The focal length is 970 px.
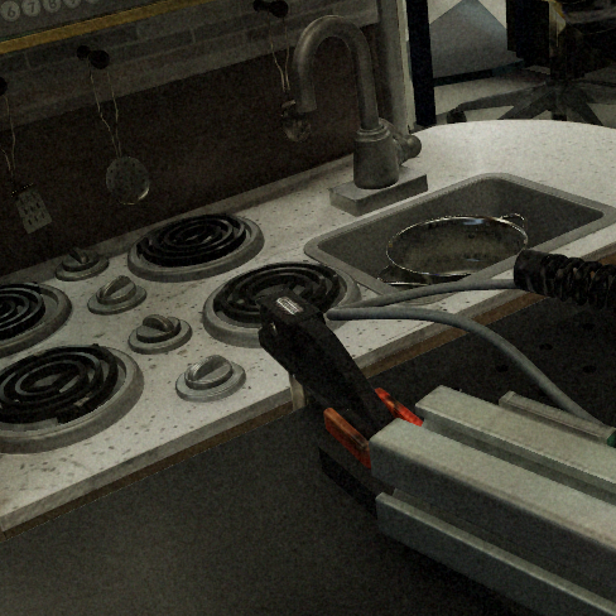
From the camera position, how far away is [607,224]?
87.4 centimetres

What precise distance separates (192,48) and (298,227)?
207 millimetres

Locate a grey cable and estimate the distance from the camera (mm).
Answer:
(465, 323), 380 mm

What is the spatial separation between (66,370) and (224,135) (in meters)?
0.387

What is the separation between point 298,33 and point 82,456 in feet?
1.798

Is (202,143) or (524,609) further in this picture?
(202,143)

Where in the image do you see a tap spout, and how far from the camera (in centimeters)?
(306, 101), 89.8 centimeters

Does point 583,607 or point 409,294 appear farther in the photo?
point 409,294

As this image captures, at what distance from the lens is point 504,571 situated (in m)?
0.294

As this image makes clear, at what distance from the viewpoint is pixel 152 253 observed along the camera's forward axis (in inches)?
36.27

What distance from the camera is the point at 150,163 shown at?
39.73 inches

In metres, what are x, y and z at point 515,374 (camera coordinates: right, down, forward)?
(0.087, 0.028, 0.408)

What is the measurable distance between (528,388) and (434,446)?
10.4cm

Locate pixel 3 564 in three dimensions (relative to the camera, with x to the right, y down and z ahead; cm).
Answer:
(-11.5, 9.7, 36.4)

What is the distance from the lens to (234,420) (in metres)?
0.692

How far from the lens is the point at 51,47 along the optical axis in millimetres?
892

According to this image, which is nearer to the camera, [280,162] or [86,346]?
[86,346]

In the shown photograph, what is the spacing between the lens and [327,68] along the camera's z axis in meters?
1.083

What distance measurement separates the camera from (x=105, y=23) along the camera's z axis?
0.775m
